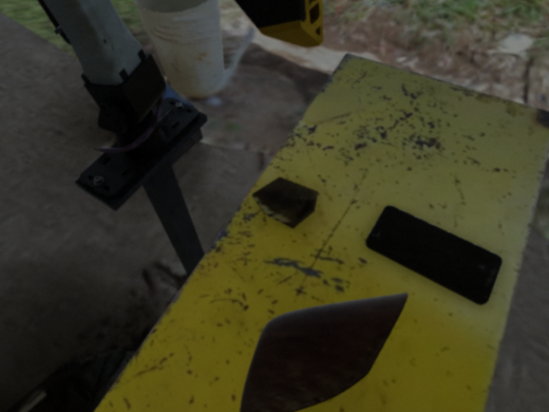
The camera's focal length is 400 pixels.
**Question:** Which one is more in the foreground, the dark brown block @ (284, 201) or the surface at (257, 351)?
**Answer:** It's the surface at (257, 351).

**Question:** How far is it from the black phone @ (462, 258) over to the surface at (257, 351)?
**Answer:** About 29 cm, straight-line.

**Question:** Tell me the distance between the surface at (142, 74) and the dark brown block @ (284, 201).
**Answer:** About 23 cm, straight-line.

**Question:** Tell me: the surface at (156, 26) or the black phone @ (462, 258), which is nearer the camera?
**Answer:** That's the black phone @ (462, 258).

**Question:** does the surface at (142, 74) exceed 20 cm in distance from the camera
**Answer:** Yes.

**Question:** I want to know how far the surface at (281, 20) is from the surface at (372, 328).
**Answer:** 23 cm

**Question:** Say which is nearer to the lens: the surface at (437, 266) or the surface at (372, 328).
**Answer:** The surface at (372, 328) is closer.

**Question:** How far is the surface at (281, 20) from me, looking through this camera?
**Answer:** Maybe 24 cm.

